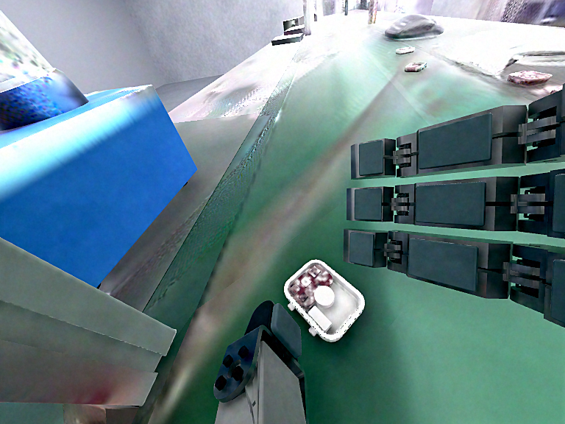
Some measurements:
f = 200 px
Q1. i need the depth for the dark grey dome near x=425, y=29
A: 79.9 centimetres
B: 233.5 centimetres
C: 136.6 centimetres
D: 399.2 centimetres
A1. A

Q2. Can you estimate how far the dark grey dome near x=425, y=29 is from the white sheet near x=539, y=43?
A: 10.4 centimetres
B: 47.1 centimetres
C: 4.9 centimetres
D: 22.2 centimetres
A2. B

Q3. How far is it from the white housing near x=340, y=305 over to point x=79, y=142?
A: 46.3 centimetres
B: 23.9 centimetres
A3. B

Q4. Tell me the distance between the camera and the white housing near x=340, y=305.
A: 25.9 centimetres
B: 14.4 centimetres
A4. B

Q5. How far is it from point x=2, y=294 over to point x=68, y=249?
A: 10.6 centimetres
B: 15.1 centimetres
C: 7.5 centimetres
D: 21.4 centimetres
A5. A

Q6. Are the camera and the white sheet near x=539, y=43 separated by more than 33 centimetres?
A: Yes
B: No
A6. A

